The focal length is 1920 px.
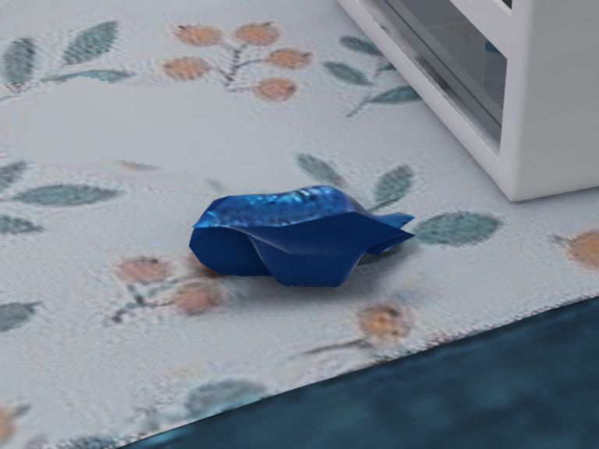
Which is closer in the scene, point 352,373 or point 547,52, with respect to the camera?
point 352,373

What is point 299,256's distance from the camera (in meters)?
0.694

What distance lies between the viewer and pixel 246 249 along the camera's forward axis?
0.704 metres

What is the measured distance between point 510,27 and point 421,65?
0.119 metres

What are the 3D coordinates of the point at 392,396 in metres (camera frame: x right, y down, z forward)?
(0.032, 0.059, 0.654)

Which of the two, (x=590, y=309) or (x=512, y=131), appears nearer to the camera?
(x=590, y=309)

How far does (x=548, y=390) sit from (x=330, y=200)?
10.4 centimetres

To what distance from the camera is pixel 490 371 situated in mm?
667

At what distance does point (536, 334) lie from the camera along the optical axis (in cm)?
68.6

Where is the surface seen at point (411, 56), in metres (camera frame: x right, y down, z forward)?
(0.049, -0.073, 0.837)

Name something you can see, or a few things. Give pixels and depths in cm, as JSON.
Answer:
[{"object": "blue packet", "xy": [242, 238], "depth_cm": 70.1}]

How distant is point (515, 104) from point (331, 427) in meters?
0.168

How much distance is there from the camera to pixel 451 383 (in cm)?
66.1

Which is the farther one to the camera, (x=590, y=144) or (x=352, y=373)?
(x=590, y=144)

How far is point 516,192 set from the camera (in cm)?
75.6

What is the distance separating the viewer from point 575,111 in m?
0.745

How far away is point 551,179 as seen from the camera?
0.759 m

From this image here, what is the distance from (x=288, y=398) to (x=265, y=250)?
0.213 ft
